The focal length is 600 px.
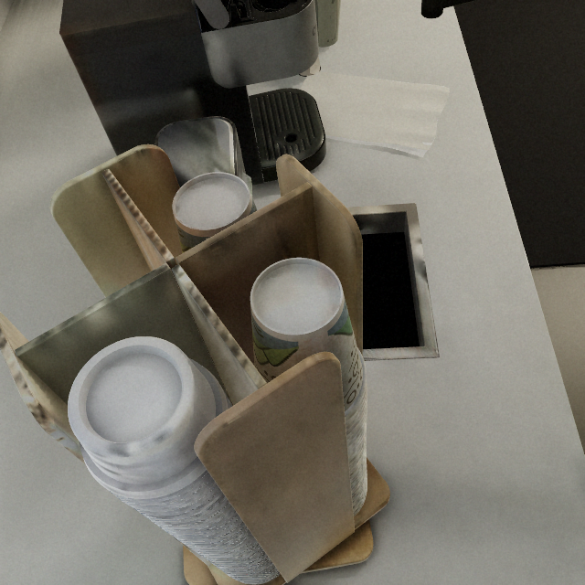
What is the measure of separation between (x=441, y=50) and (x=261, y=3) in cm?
48.8

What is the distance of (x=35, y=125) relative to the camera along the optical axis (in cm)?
120.9

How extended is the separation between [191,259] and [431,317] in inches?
21.97

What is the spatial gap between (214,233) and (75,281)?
0.619m

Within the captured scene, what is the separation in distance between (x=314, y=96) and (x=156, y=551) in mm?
848

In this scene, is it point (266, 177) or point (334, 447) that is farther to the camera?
point (266, 177)

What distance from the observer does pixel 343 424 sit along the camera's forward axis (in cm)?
41.8

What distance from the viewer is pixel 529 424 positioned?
2.515 feet

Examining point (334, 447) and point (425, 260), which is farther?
point (425, 260)

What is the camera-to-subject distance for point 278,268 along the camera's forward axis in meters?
0.394

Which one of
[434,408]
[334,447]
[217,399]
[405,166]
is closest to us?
[217,399]

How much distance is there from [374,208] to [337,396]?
658mm

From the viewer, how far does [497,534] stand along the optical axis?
698 millimetres

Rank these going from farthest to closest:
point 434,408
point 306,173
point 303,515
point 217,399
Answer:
point 434,408 → point 303,515 → point 306,173 → point 217,399

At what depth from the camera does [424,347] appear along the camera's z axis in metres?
0.841

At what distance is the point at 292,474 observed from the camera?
0.429 metres

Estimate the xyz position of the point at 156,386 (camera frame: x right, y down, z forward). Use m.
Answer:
(-0.078, 0.054, 0.348)

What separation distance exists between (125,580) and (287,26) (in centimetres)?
73.8

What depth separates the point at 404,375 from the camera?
0.822m

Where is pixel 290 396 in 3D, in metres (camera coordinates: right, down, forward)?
(-0.001, 0.058, 0.336)

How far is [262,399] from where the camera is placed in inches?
12.57

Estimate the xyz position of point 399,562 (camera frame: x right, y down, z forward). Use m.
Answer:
(0.123, 0.310, 0.692)

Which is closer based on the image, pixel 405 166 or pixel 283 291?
pixel 283 291
